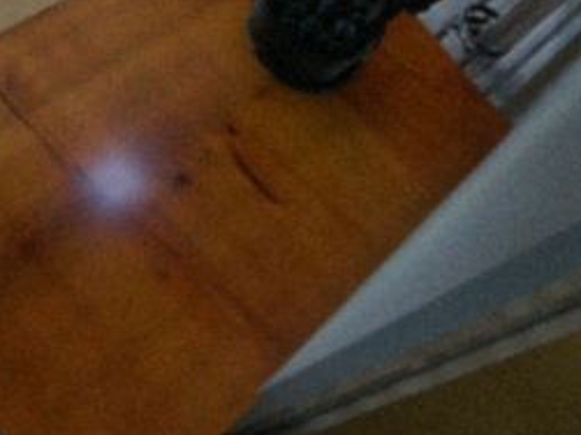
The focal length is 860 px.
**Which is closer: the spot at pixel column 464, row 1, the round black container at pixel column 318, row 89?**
round black container at pixel column 318, row 89

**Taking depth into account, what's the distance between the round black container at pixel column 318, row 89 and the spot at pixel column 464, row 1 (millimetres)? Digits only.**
266

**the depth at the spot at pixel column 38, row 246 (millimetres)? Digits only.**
634

